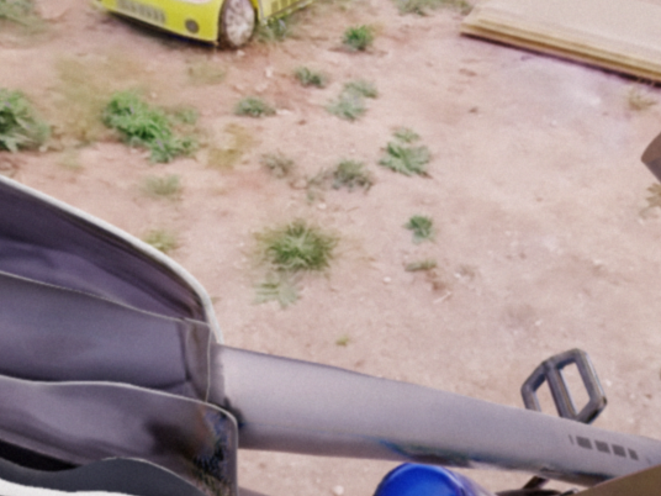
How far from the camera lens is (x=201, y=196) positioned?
1.571 metres

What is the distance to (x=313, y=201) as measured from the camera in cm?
155.8

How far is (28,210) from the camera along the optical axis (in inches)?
11.10

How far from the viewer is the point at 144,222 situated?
4.892 ft

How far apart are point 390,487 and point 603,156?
164.9cm

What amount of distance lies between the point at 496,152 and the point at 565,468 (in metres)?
1.524

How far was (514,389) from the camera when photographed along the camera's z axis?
1.125 metres

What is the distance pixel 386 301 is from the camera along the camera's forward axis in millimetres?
1309

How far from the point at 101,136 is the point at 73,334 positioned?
5.165ft

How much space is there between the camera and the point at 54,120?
1.758 m

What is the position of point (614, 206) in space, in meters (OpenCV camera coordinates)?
(0.806, -0.122, 1.546)

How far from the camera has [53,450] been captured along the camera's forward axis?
197mm

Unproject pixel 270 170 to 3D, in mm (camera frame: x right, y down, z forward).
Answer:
(-120, -188, 1616)

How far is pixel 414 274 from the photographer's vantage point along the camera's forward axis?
4.489 ft

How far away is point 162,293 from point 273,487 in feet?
2.591

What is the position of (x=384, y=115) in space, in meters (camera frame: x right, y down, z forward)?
(0.192, -0.403, 1.886)

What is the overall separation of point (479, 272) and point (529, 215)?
0.893 ft
